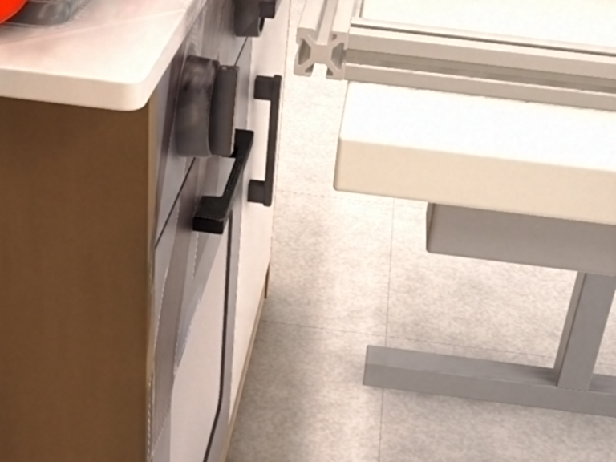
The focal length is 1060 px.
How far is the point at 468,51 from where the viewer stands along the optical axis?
403mm

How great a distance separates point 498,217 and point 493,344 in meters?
0.788

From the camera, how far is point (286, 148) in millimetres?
1543

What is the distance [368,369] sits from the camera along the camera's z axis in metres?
1.070

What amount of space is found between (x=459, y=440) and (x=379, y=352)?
0.405ft

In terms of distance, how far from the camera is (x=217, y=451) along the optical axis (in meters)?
0.866

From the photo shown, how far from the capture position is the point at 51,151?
0.440m

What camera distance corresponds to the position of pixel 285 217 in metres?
1.367

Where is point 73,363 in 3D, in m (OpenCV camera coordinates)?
(-0.110, 0.062, 0.495)

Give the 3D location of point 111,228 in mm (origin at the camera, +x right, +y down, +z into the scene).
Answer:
(-85, -1, 456)

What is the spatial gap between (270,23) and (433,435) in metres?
0.428

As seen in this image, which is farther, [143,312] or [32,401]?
[32,401]

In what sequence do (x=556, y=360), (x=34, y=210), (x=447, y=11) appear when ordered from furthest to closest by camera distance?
(x=556, y=360), (x=447, y=11), (x=34, y=210)

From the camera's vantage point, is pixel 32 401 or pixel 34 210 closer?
pixel 34 210

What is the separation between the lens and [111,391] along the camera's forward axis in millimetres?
501

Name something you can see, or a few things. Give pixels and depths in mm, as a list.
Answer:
- stove knob (219, 95): 502 mm

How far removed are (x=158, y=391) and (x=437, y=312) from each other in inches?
27.95

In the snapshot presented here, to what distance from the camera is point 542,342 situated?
3.852 ft
